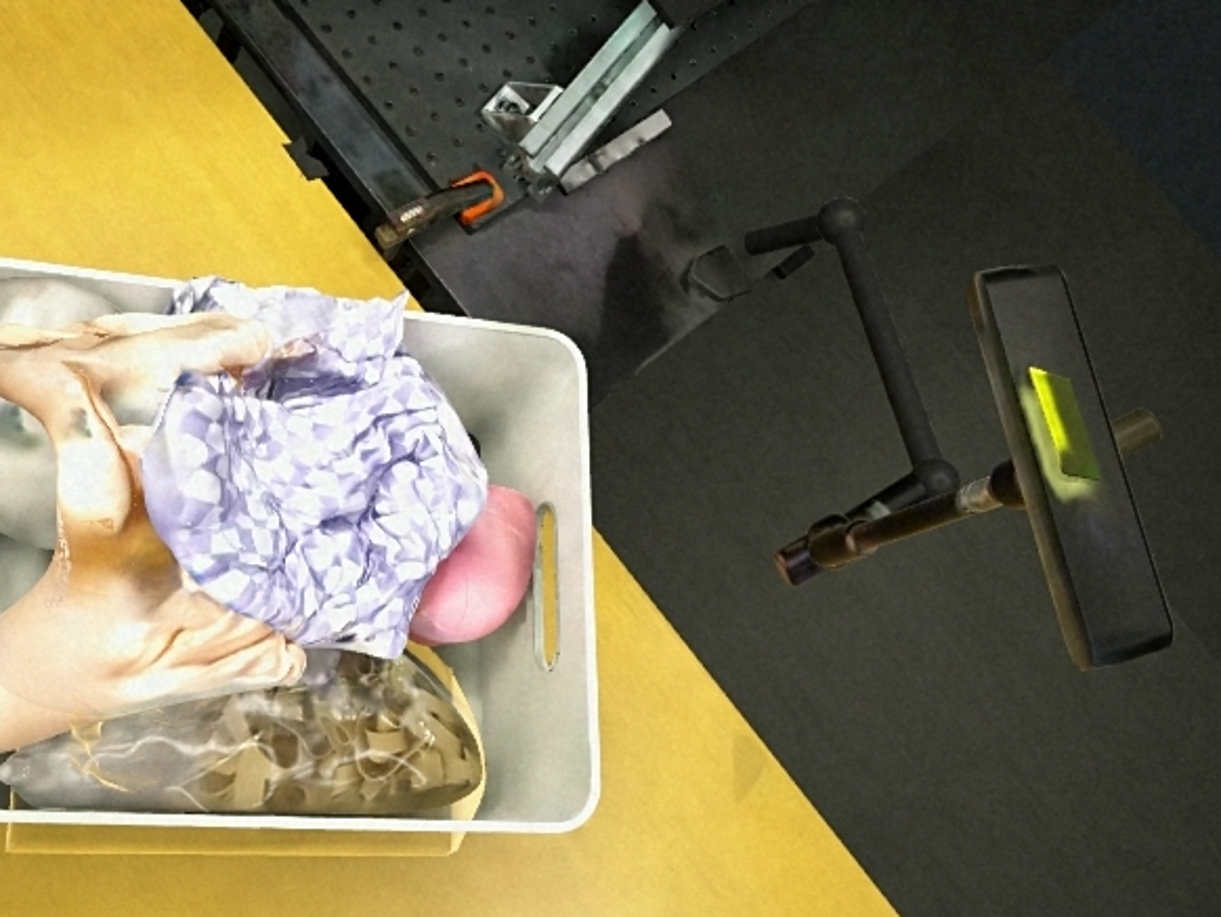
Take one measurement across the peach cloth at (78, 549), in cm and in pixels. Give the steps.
True span ≈ 18.3 cm
Endpoints: (56, 329), (95, 708)
Span in the image = √((95 - 56)² + (708 - 329)²) = 381 px
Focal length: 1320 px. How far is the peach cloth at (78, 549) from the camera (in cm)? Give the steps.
Distance = focal length · true span / span in the image = 1320 · 18.3 / 381 = 63.4 cm
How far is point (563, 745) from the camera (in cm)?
75.5
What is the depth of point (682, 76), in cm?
108.7
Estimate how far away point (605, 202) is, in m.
1.038
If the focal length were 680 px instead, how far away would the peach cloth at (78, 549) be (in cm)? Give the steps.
Distance = focal length · true span / span in the image = 680 · 18.3 / 381 = 32.7 cm
